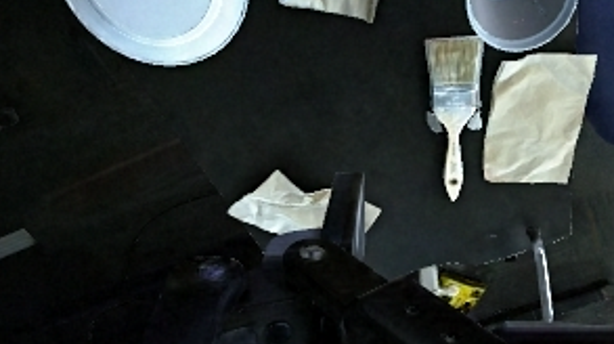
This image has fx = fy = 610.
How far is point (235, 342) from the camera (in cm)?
11.8
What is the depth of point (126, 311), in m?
1.870
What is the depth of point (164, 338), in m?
0.097
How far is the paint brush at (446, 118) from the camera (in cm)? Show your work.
True size ≈ 5.7 cm
Endpoints: (428, 118), (479, 118)
Size in pixels = 479 − 428 = 51 px
Distance = focal length × true size / size in pixels = 610 × 5.7 / 51 = 68.2 cm
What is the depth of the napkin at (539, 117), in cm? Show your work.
True size ≈ 10.5 cm
Endpoints: (490, 110), (580, 123)
Size in pixels = √((580 − 490)² + (123 − 110)²) = 91 px
Distance = focal length × true size / size in pixels = 610 × 10.5 / 91 = 70.4 cm
